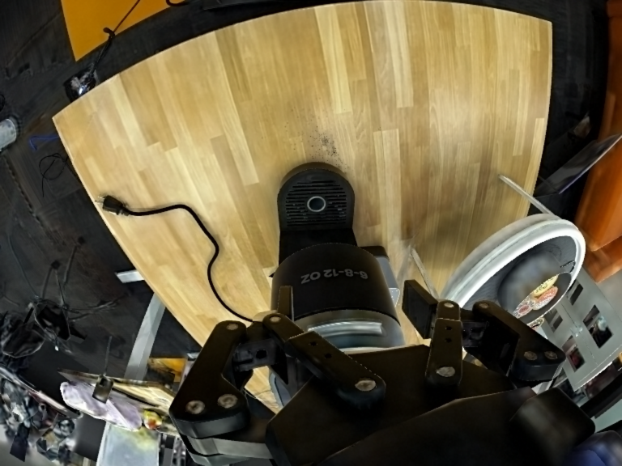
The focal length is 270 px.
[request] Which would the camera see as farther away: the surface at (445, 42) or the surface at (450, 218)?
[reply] surface at (450, 218)
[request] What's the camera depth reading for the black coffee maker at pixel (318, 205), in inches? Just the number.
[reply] 18.0
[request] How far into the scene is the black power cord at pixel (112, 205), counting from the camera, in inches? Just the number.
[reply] 16.0
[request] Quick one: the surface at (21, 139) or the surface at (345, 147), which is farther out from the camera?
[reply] surface at (21, 139)
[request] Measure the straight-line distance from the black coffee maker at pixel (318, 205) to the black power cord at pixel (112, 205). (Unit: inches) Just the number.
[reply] 14.8
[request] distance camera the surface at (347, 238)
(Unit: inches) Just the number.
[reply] 17.2
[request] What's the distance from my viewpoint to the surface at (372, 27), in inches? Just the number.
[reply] 11.5
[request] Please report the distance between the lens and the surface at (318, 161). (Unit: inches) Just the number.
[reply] 16.2
